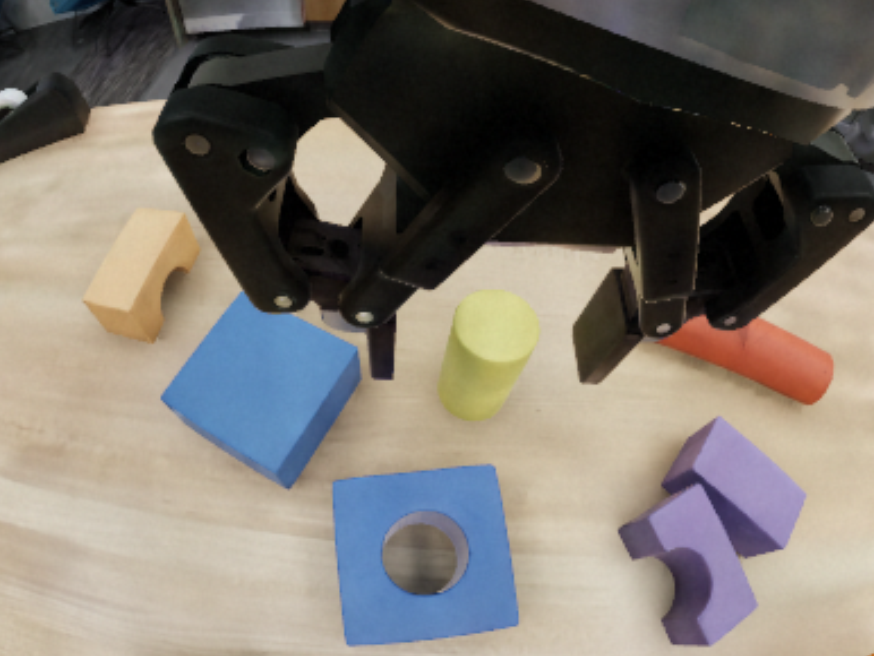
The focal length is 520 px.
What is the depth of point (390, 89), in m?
0.067
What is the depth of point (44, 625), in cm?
22.8
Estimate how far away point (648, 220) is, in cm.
7.8
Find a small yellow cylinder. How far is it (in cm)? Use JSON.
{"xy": [472, 374], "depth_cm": 23.1}
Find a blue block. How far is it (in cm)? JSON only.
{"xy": [361, 523], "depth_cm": 22.1}
